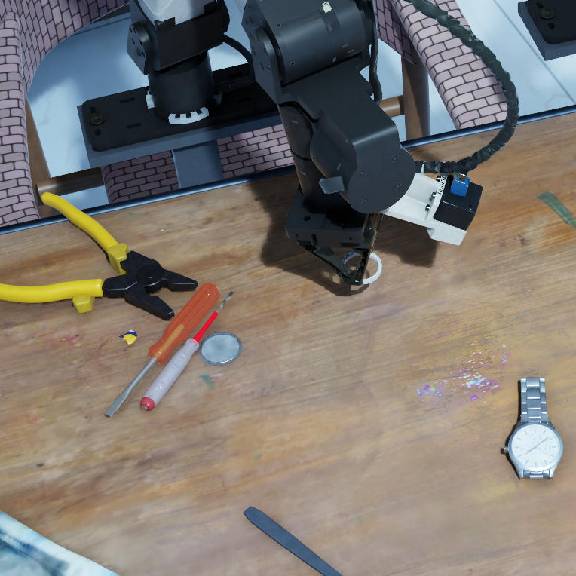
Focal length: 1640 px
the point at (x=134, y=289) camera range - 1.45 m.
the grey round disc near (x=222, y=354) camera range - 1.41 m.
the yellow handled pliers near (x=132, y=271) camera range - 1.47 m.
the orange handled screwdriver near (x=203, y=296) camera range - 1.43 m.
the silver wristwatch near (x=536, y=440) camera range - 1.29 m.
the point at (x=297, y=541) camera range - 1.27 m.
